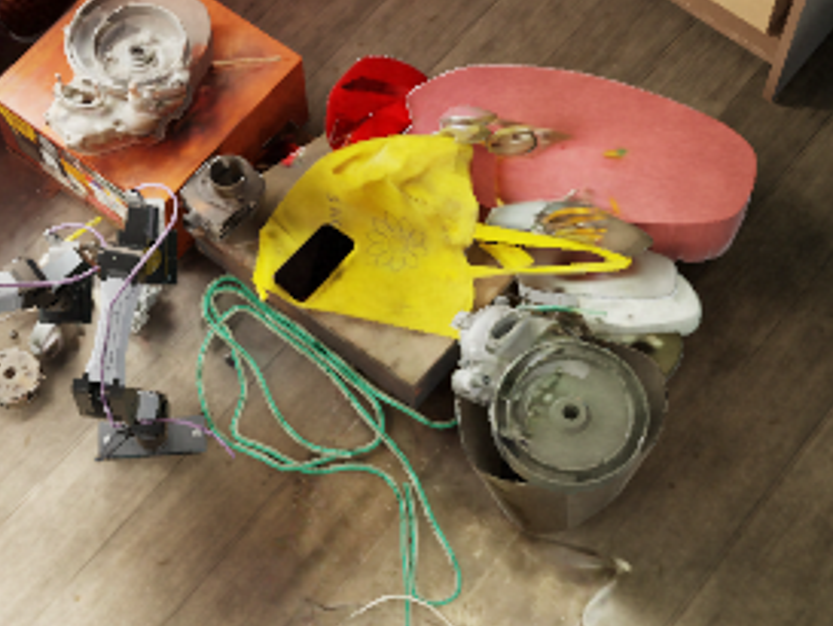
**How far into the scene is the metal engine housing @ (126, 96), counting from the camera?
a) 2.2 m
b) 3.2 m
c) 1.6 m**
b) 3.2 m

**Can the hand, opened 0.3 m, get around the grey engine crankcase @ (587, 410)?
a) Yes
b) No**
b) No

